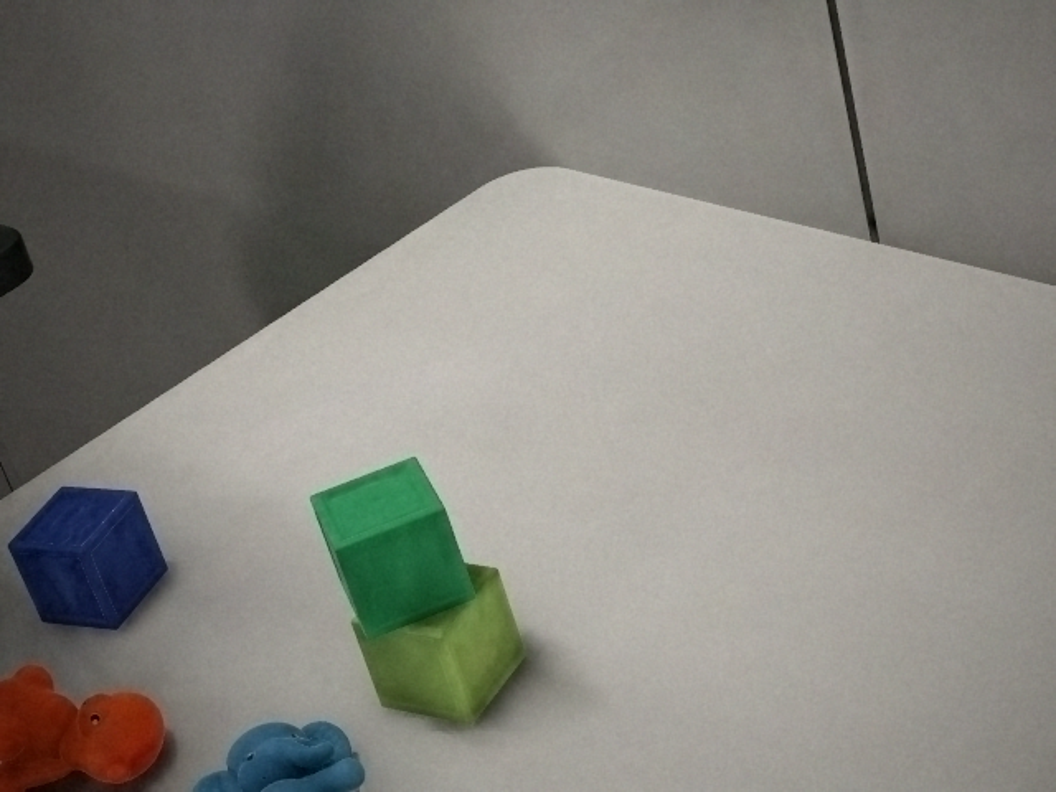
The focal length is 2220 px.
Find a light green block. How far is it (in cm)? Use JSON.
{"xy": [457, 683], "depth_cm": 104.0}
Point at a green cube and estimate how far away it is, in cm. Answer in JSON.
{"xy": [373, 520], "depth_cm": 102.3}
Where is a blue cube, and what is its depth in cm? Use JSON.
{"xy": [111, 551], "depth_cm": 118.7}
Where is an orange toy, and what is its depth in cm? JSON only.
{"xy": [136, 740], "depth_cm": 106.4}
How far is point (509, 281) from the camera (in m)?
1.423
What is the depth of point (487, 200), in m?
1.530
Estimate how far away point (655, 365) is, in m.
1.292
